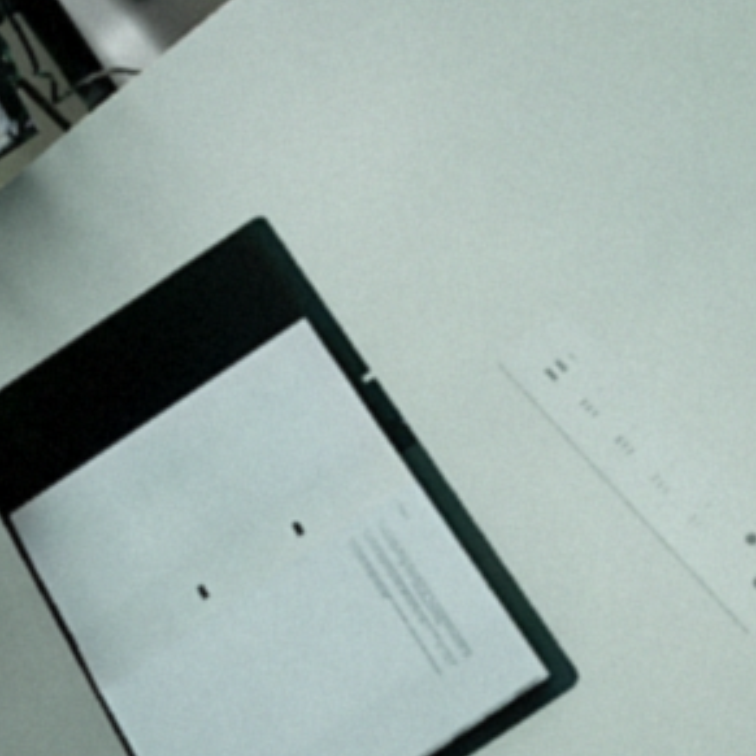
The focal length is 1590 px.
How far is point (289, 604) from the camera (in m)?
1.235
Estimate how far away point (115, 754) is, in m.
1.241
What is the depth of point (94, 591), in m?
1.281
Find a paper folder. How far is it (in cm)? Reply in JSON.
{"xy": [185, 422], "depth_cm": 131.6}
